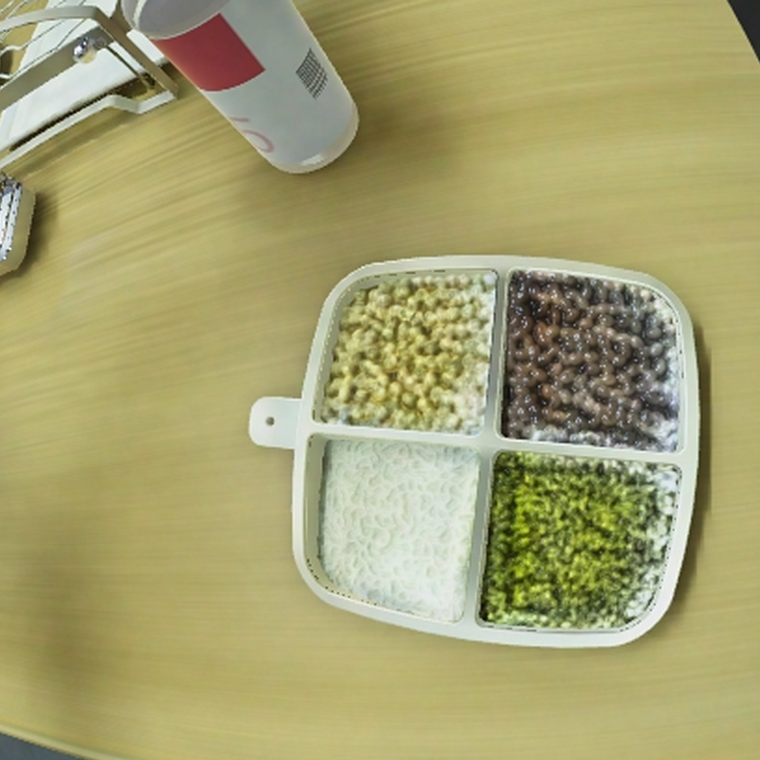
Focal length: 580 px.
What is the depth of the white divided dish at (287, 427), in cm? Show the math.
True span ≈ 16.5 cm
Edges: (461, 638), (485, 255)
Span in the image = sqrt((485 - 461)^2 + (638 - 255)^2) = 384 px
Depth = focal length * true span / span in the image = 580 * 16.5 / 384 = 24.9 cm
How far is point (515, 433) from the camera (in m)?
0.24
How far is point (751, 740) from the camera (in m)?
0.22
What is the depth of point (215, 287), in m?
0.31
